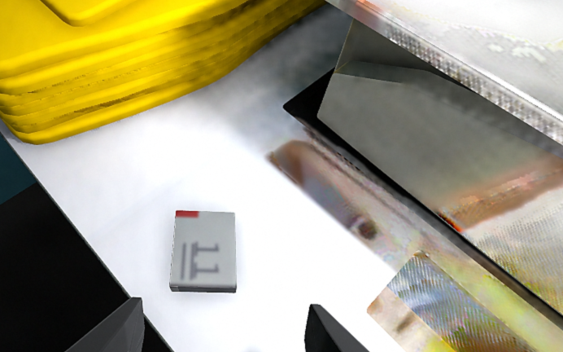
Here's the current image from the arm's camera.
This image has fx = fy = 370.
the point at column 526, row 11 to the small grey block at column 194, row 252 dist ... 5.1 inches
the small grey block at column 194, row 252 camera range ... 5.6 inches
the point at column 41, row 338 distance to camera ... 28.2 inches
range to the point at column 195, row 237 ... 5.8 inches
